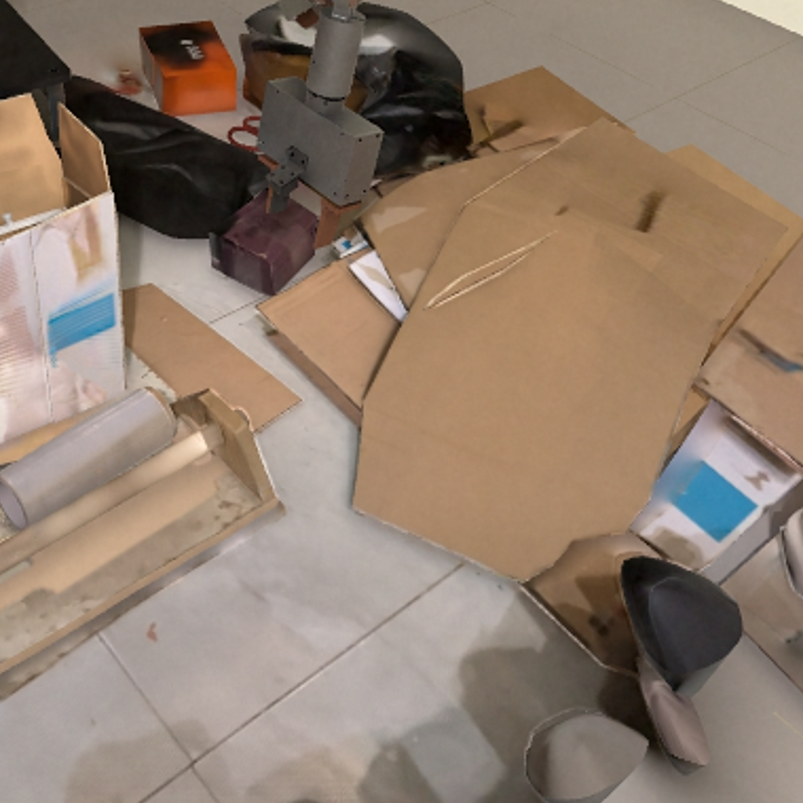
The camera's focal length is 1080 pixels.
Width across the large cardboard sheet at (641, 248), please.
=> 37 cm
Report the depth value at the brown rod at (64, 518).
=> 119 cm
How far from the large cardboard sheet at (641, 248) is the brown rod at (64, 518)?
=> 86 cm
